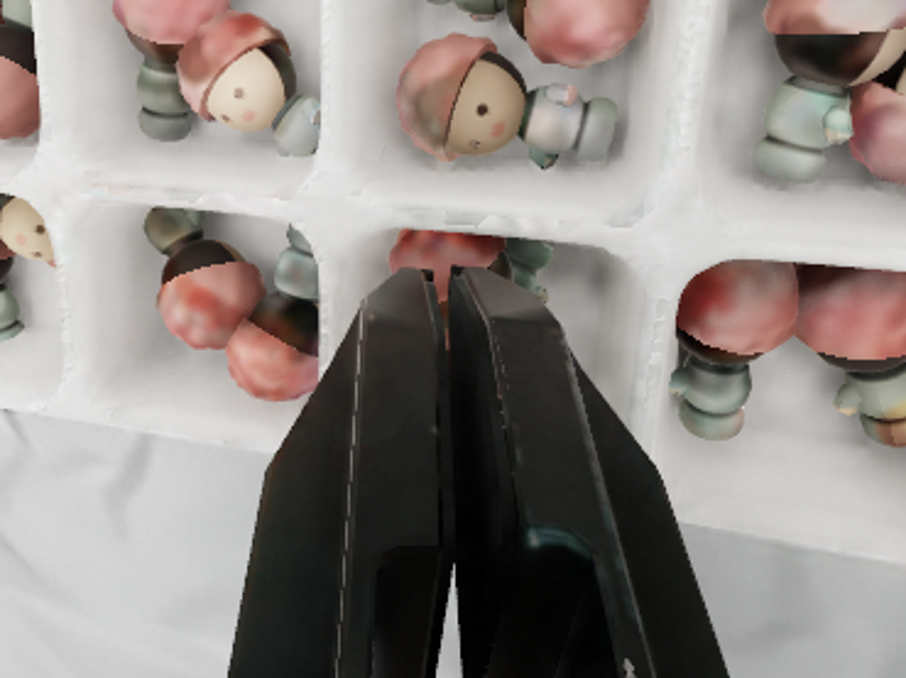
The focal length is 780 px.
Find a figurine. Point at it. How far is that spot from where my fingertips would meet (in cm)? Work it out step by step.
Where the fingertips would meet: pixel (449, 280), depth ≈ 10.9 cm
Figurine: pixel (860, 20), depth ≈ 9.5 cm
Ahead = object depth - fingertip depth = 9.5 - 10.9 = -1.4 cm
Right of the fingertips ≈ 4.9 cm
Down from the fingertips ≈ -3.2 cm
Straight-line distance = √(ahead² + right² + down²) = √((-1.4)² + 4.9² + (-3.2)²) = 6.0 cm
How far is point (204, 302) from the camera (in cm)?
13.2
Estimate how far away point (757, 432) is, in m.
0.126
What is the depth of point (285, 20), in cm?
13.3
